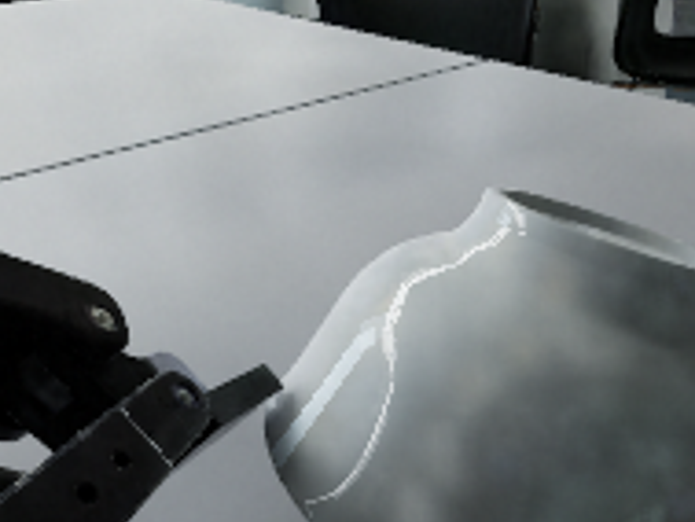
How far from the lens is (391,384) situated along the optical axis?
0.428ft

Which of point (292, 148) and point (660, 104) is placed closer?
point (292, 148)

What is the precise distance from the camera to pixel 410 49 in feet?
2.264

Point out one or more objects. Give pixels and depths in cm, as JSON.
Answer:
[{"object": "white bowl", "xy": [465, 413], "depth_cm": 12.1}]

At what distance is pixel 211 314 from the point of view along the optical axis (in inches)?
11.30

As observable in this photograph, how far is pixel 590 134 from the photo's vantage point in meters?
0.460

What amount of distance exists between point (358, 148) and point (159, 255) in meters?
0.166

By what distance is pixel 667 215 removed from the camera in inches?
13.92

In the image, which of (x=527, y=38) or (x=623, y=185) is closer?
(x=623, y=185)

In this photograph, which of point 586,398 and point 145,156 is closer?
point 586,398

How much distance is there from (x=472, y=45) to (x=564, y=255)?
97.1 cm

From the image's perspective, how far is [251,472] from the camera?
21.2 centimetres

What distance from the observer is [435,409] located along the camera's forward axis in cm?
12.4

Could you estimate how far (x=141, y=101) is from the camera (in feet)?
1.845

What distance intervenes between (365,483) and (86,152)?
15.42 inches

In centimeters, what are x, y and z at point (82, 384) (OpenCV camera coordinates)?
(-4.2, 1.9, 11.2)

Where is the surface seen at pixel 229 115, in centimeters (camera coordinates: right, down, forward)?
(-8.8, -10.8, 52.0)

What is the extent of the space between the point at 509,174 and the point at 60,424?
331 mm
